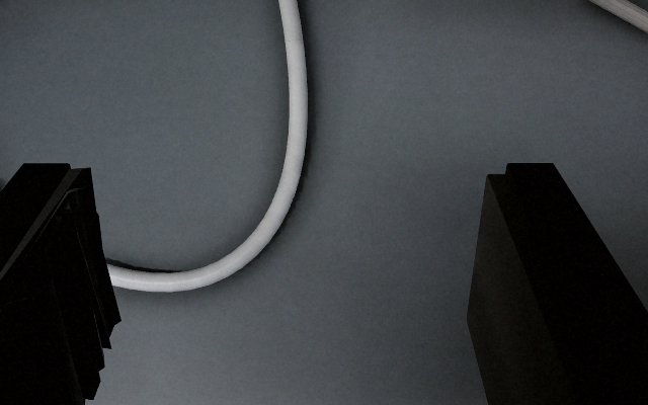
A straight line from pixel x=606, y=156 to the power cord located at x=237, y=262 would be 15.3 centimetres long.
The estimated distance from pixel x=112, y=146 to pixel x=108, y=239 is 3.8 centimetres.
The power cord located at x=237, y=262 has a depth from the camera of 26.5 centimetres.
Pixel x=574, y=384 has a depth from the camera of 6.4 centimetres.
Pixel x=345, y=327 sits 26.7 centimetres from the camera.
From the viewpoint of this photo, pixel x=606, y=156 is 28.4 centimetres away.
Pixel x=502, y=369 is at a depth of 8.9 centimetres.
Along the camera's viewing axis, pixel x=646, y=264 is 27.4 centimetres out.
